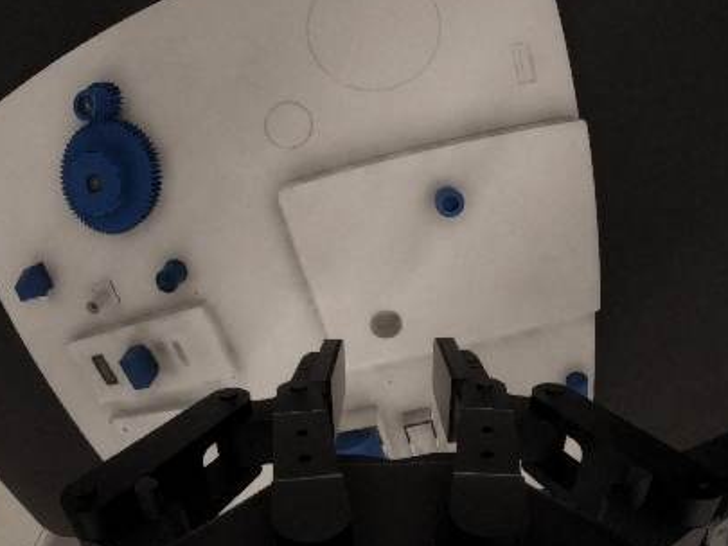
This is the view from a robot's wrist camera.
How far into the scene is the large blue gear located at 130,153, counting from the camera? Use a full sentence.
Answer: The distance between the lens and the large blue gear located at 130,153 is 19.7cm.
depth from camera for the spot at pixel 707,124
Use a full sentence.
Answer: As far as I can tell, the spot at pixel 707,124 is 19.5cm from the camera.
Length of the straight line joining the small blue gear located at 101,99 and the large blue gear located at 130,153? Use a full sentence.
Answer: The Euclidean distance from the small blue gear located at 101,99 to the large blue gear located at 130,153 measures 3.2cm.
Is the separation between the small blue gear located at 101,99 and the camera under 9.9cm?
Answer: No.
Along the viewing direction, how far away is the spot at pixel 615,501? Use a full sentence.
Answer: The distance from the camera to the spot at pixel 615,501 is 7.2cm.
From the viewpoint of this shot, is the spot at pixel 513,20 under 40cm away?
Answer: Yes.
